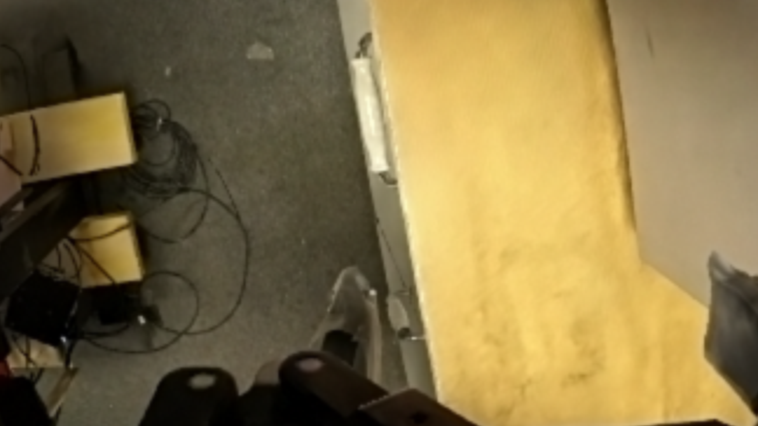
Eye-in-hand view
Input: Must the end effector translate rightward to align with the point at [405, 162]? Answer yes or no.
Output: no
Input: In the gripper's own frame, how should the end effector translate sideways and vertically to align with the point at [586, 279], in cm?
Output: 10.7 cm right, then 13.9 cm down
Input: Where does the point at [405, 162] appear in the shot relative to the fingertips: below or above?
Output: above
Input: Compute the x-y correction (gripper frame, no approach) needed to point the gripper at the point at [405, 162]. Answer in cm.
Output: 4.2 cm left, then 3.3 cm down
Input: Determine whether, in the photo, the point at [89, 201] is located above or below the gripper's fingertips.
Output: above
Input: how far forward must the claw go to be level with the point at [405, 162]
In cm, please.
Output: 32.3 cm
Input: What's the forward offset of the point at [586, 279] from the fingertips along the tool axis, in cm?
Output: 35.1 cm
